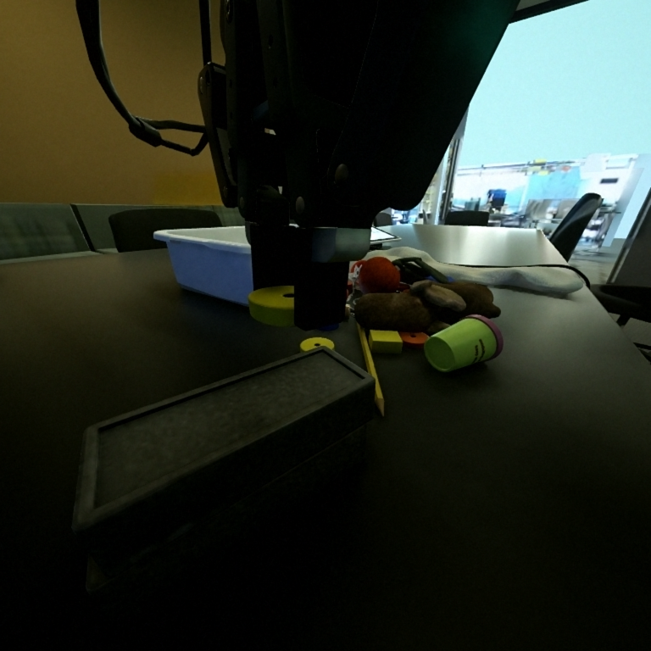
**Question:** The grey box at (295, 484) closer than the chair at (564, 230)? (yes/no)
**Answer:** yes

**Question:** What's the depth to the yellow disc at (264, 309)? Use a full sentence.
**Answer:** The camera is separated from the yellow disc at (264, 309) by 102 mm.

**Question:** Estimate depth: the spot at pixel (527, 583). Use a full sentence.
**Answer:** The camera depth at the spot at pixel (527, 583) is 108 mm.

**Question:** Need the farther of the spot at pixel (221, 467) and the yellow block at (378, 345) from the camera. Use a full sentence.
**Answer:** Of the pair the spot at pixel (221, 467) and the yellow block at (378, 345), the one farther out is the yellow block at (378, 345).

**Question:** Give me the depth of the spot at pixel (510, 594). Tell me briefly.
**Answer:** The spot at pixel (510, 594) sits 105 mm from the camera.

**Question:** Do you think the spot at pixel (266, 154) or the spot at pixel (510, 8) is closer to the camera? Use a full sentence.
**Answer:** Of the spot at pixel (266, 154) and the spot at pixel (510, 8), the lower depth value goes to the spot at pixel (510, 8).

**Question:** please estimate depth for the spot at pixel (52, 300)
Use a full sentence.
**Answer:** Along the camera's viewing axis, the spot at pixel (52, 300) is 425 mm out.

